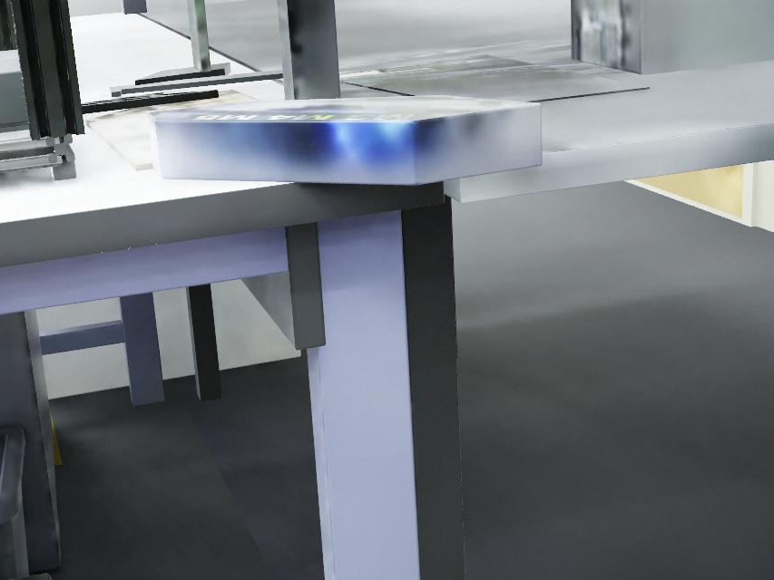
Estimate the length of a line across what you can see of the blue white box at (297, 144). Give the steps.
Real size ≈ 28.7 cm
Edges: (151, 149), (541, 136)
Size in pixels = √((541 − 151)² + (149 − 136)²) = 390 px
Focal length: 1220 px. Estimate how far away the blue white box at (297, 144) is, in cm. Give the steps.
Distance = focal length × real size / size in pixels = 1220 × 28.7 / 390 = 89.8 cm
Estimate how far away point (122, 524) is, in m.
2.255
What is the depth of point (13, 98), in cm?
98.8
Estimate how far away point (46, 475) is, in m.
2.062
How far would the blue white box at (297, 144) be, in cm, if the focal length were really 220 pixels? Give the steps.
Distance = focal length × real size / size in pixels = 220 × 28.7 / 390 = 16.2 cm
